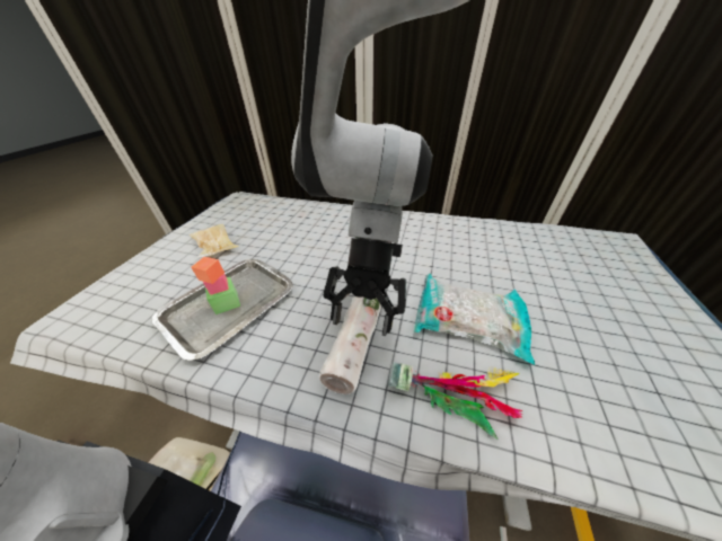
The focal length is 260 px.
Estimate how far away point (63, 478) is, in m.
0.264
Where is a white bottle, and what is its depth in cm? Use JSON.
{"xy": [361, 318], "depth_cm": 46.9}
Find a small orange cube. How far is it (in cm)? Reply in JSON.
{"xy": [211, 269], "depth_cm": 49.5}
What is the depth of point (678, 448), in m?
0.363
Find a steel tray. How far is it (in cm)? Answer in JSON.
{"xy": [182, 319], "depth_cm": 54.5}
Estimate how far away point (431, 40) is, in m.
0.964
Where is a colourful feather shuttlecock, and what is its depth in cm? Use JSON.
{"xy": [404, 374], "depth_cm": 40.7}
